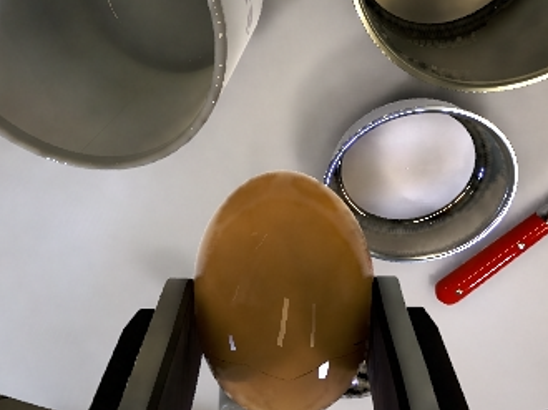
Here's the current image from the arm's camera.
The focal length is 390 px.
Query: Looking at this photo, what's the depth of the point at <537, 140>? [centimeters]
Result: 20.6cm
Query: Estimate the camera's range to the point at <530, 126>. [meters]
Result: 0.202m
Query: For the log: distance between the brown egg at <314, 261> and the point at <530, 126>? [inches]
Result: 7.4in
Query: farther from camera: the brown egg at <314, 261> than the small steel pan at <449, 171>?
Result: no
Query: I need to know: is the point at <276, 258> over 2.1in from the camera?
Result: yes
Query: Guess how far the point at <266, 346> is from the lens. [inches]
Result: 3.1in
